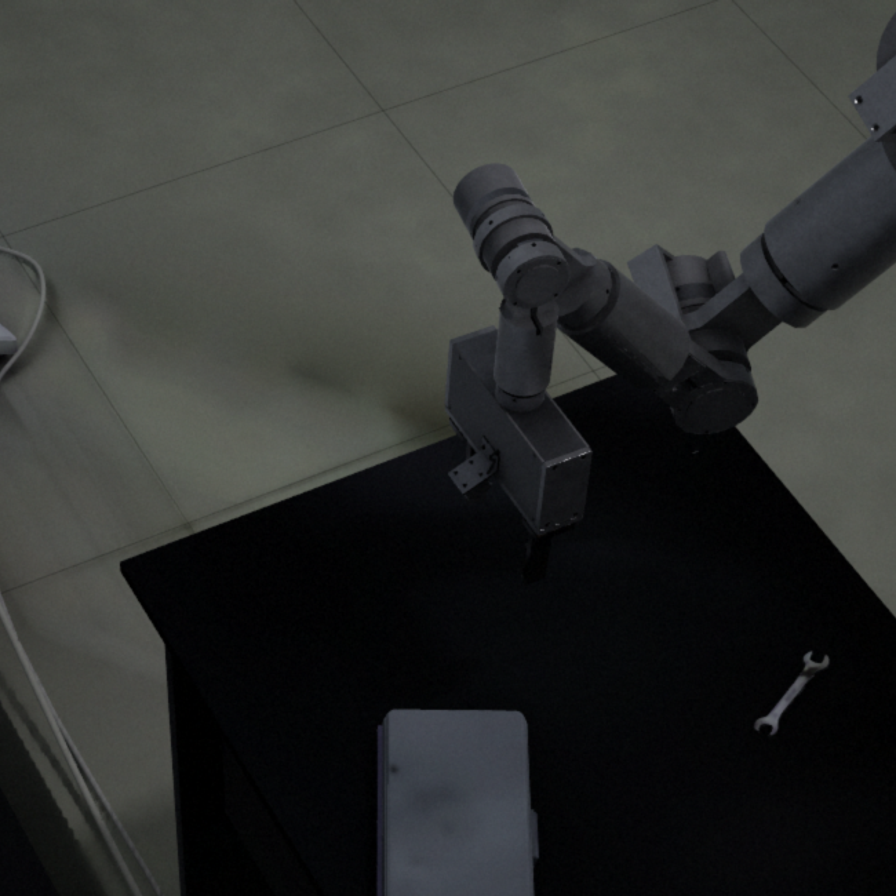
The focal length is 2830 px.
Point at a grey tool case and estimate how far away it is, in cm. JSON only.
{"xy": [447, 895], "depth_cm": 232.1}
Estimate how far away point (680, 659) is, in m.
2.540
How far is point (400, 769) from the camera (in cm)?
240.5
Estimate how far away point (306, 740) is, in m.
2.470
